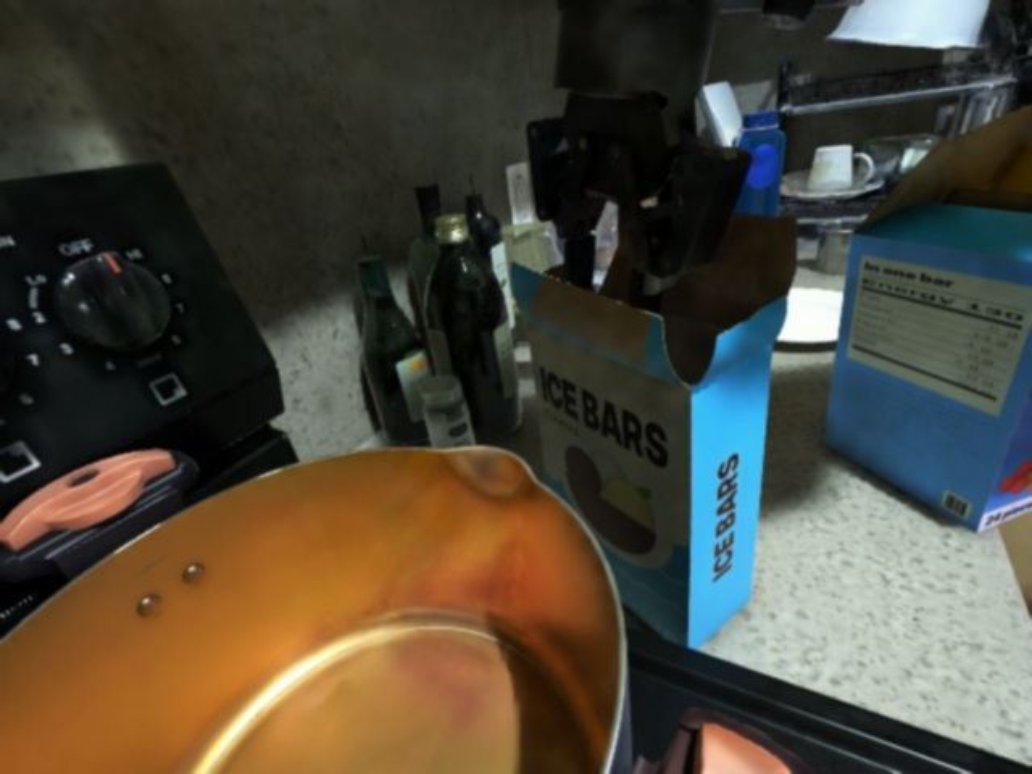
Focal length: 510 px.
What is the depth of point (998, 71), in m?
0.935
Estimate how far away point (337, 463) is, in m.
0.267
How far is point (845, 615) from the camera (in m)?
0.346
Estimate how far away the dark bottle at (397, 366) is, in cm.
57.9
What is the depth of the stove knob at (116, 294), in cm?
27.7
